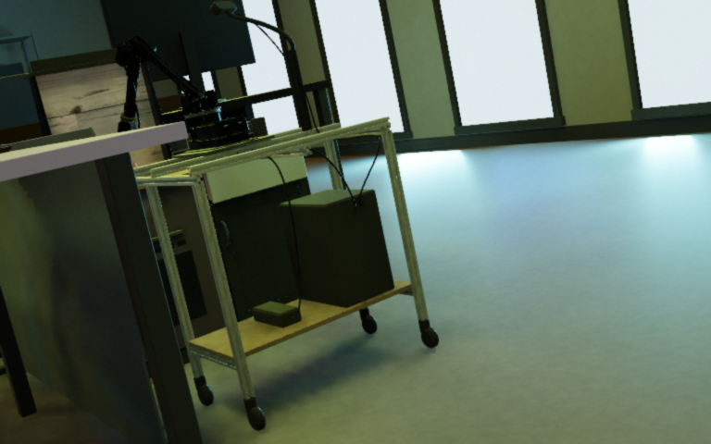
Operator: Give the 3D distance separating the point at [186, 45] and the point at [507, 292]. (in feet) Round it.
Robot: Roughly 6 ft.
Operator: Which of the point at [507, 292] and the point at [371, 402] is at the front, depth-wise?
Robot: The point at [371, 402] is closer to the camera.
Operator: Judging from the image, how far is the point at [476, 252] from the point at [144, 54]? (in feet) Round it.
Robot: Just about 5 ft.
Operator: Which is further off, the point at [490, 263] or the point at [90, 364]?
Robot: The point at [490, 263] is farther.
